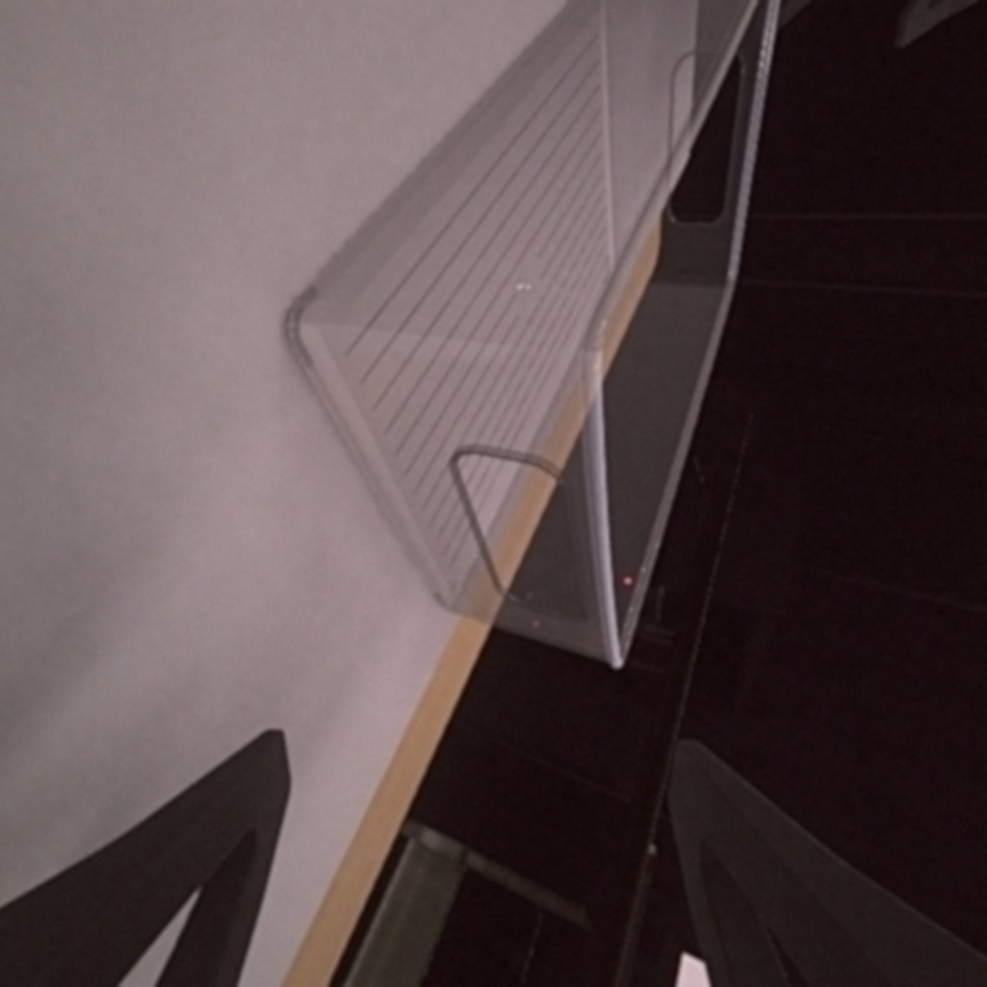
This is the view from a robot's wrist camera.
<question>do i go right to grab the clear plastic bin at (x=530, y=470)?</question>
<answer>Yep.</answer>
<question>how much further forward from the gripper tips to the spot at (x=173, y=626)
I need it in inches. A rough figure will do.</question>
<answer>About 1 inch.</answer>
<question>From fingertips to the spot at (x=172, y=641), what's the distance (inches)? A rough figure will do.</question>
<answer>About 3 inches.</answer>
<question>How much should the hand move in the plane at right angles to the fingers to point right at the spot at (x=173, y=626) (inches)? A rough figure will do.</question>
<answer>3 inches left, 0 inches up.</answer>
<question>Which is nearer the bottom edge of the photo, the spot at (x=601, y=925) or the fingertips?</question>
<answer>The spot at (x=601, y=925) is closer to the bottom edge than the fingertips.</answer>
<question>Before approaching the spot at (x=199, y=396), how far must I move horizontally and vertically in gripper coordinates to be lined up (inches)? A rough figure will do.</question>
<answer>You'd move 2 inches left and 2 inches up.</answer>
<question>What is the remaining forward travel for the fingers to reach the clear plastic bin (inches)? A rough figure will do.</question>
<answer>About 8 inches.</answer>
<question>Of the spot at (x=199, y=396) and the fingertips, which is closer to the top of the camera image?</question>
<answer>The spot at (x=199, y=396) is closer to the top edge than the fingertips.</answer>
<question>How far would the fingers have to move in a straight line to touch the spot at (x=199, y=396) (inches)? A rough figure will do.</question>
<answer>About 4 inches.</answer>
